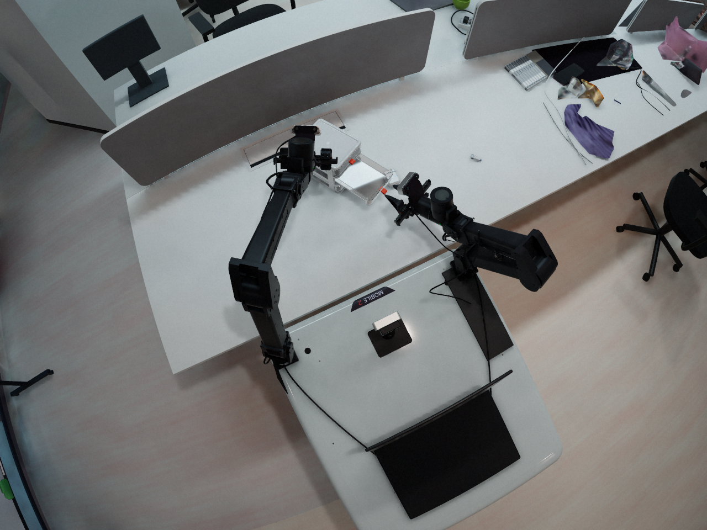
### Between the spot at (116,206) and the laptop at (468,433), what's closest to the camera?
the laptop at (468,433)

### Which of these two is further from the camera: the spot at (344,488), the spot at (341,226)?
the spot at (341,226)

### Which is nearer in depth, the spot at (597,15) or the monitor at (133,43)?
the monitor at (133,43)

### How far back from the lens is the purple cloth at (603,136)? Round it.
122 cm

### Tell me which of the spot at (490,130) and the spot at (158,413) is more distant from the lens.
the spot at (158,413)

### What's the depth to the spot at (326,327)? Round it.
105 cm

